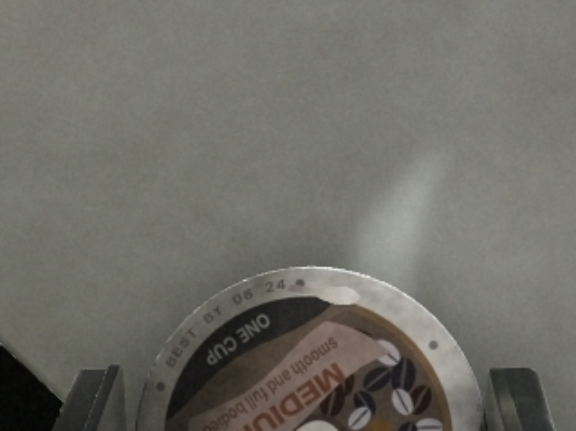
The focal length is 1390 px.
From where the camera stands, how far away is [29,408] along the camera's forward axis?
1.105 meters

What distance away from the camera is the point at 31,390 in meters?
1.107

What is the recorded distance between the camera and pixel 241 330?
19.9 cm

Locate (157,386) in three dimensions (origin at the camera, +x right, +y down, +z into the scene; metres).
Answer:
(-0.019, 0.025, 0.199)

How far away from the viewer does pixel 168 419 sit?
0.198 meters

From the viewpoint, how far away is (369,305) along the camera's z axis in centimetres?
20.0

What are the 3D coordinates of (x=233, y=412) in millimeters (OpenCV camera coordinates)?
(-8, 28, 198)

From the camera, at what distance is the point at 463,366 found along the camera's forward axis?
0.198 metres

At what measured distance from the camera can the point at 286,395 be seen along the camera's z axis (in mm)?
198

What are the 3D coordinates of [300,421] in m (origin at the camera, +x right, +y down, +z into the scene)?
(0.002, 0.029, 0.197)

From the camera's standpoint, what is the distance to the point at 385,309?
19.9cm

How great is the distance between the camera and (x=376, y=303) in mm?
200
